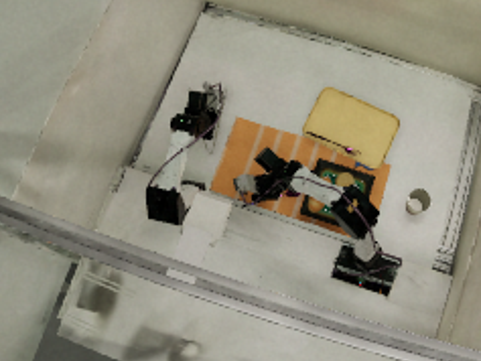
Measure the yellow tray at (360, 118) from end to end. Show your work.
Actual span ≈ 31.0 cm
Edge pixels: (312, 109), (391, 145)
Span in pixels = √((391 − 312)² + (145 − 109)²) = 87 px
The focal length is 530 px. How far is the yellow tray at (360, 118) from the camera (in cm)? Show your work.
Distance = focal length × actual span ÷ span in pixels = 530 × 31.0 ÷ 87 = 188.9 cm
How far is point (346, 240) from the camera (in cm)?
167.6
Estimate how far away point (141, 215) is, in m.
1.820
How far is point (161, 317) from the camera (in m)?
1.696
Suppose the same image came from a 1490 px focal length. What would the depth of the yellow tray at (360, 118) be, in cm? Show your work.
Distance = focal length × actual span ÷ span in pixels = 1490 × 31.0 ÷ 87 = 530.9 cm
